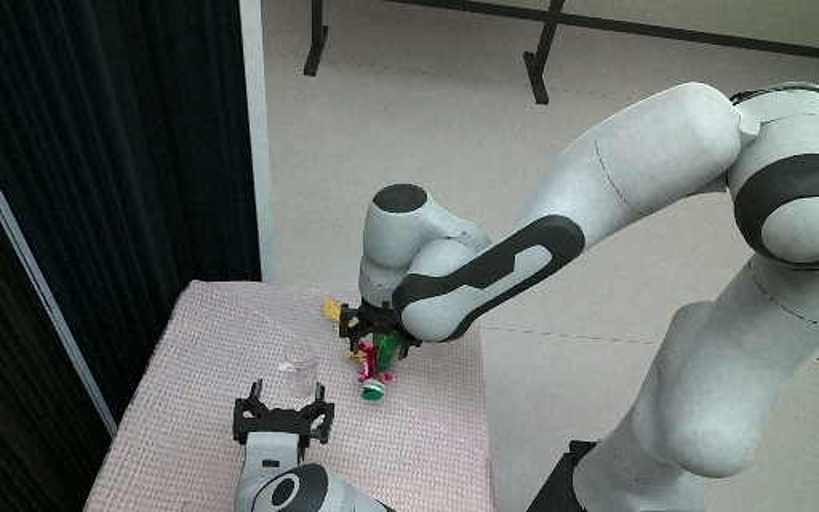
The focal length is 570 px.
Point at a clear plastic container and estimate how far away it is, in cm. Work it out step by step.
Position in the image: (299, 388)
Edges: (284, 368), (318, 368)
Apparent span = 318 − 284 = 34 px
Real span ≈ 5.8 cm
Distance = focal length × real span ÷ apparent span = 570 × 5.8 ÷ 34 = 97.2 cm
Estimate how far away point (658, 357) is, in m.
0.814
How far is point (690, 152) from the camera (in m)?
0.522
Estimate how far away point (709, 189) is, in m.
0.568
